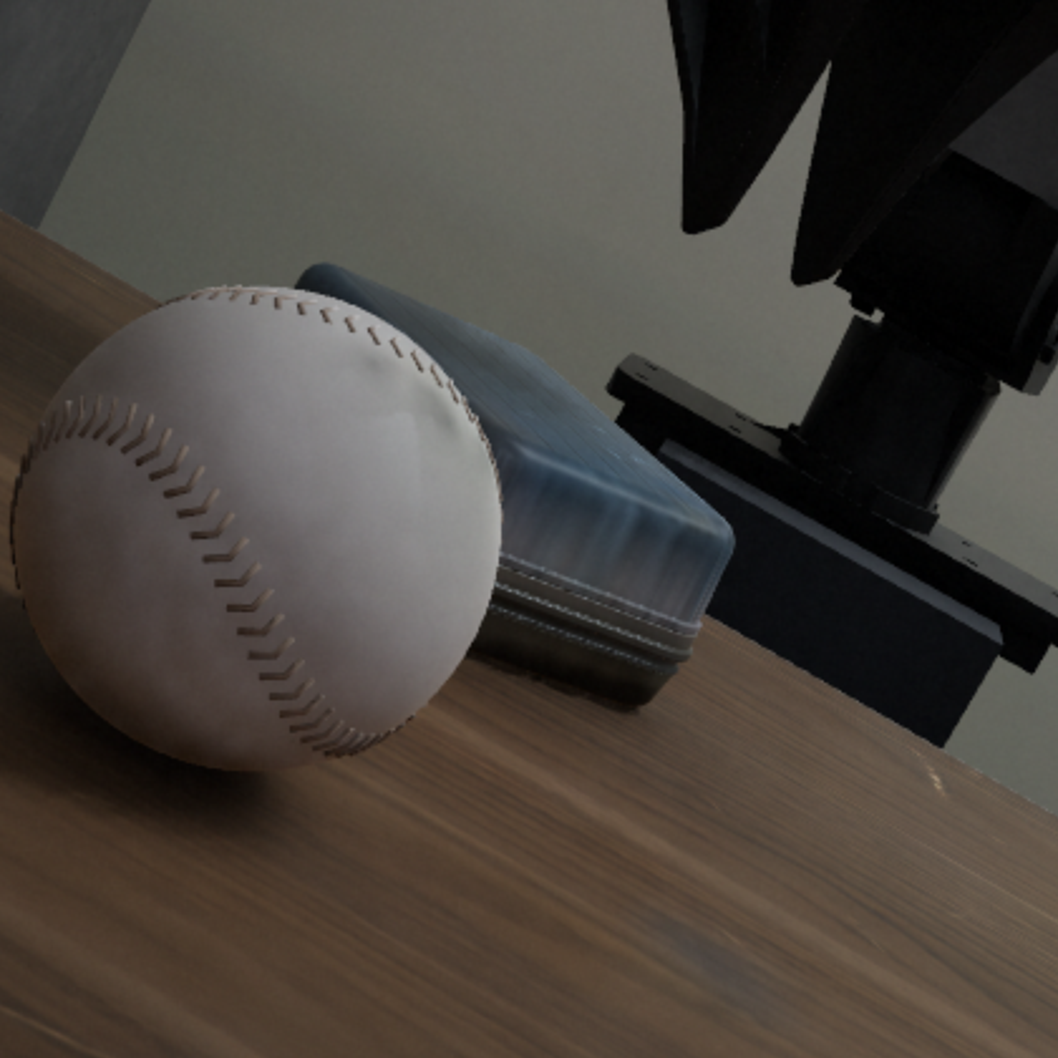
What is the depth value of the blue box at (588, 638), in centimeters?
About 55.2 centimeters.
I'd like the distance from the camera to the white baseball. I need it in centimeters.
About 36.6 centimeters.
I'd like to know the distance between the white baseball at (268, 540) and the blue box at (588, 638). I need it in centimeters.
About 19.6 centimeters.
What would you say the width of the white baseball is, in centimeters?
About 7.1 centimeters.
